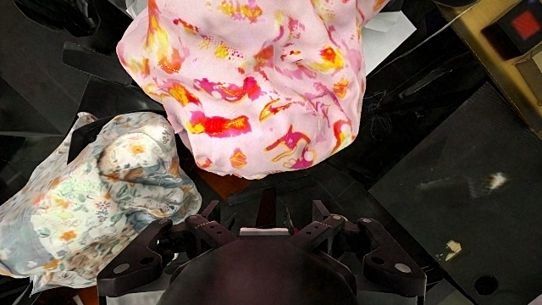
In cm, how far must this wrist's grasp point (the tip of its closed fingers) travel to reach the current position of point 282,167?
13.3

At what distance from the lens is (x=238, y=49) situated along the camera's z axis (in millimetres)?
263

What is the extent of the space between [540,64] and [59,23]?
178.7 cm

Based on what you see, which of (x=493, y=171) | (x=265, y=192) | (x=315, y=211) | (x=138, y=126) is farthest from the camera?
(x=265, y=192)

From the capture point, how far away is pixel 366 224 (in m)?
0.129

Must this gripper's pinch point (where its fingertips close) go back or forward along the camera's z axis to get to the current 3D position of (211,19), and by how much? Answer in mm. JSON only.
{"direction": "forward", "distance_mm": 27}

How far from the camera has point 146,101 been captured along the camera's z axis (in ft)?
2.659

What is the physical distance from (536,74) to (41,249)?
1.192 meters

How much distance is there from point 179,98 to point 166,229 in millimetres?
242

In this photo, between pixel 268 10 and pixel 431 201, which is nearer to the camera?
pixel 268 10

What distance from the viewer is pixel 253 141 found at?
0.298 meters

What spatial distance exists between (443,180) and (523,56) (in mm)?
421

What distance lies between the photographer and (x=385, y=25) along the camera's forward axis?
0.637 metres

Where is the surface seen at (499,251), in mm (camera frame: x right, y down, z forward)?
(771, 333, 676)

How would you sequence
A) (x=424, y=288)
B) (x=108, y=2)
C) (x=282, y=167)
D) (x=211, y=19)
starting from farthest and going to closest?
(x=108, y=2)
(x=282, y=167)
(x=211, y=19)
(x=424, y=288)

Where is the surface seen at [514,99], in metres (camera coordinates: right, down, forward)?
(0.732, -0.159, 0.602)

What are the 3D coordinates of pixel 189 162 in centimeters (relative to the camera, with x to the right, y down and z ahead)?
(-37.1, 4.4, 90.8)

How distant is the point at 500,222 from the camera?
66.6 cm

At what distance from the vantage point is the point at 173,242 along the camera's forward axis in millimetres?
132

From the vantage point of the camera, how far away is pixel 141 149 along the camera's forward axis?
348 mm

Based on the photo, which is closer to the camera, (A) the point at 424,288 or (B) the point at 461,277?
(A) the point at 424,288

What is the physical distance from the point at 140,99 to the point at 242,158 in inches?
28.98

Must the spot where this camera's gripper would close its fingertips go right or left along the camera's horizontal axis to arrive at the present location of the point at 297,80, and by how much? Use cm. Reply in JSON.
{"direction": "right", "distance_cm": 4.6}

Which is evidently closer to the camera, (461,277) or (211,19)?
(211,19)

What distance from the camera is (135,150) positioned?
345mm

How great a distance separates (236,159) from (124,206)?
24.4 centimetres

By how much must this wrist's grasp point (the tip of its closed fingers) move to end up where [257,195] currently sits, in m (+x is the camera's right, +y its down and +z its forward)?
(-0.085, 0.236, 1.154)
